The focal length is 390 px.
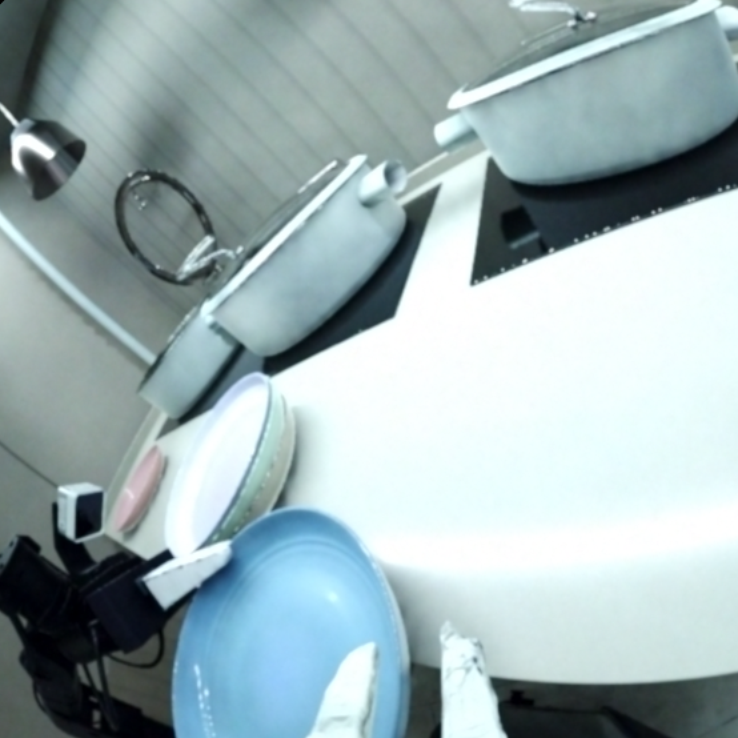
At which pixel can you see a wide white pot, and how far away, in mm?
(573,125), 243 mm

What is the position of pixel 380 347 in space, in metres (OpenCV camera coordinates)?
(0.010, -0.020, 0.350)

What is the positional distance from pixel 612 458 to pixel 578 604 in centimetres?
6.4

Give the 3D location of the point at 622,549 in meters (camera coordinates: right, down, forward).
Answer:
(0.095, 0.069, 0.114)

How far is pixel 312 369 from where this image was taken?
42.5 cm

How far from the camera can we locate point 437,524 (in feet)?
0.612

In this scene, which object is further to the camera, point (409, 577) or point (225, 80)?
point (225, 80)

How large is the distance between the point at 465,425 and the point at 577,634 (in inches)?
5.19

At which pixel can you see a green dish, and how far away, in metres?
[240, 509], 0.266 metres

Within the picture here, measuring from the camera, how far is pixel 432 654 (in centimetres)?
13.9

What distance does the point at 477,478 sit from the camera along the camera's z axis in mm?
188

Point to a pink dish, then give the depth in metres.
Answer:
(133, 510), 0.557 metres

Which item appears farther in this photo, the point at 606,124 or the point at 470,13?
the point at 470,13

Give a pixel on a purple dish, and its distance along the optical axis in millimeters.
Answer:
(204, 492), 377 millimeters

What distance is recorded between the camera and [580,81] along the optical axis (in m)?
0.209

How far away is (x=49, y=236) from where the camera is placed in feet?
3.042

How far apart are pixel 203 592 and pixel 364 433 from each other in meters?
0.168

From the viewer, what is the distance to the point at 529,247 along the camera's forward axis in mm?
283

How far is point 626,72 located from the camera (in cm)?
18.4

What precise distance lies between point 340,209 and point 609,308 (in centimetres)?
33.2
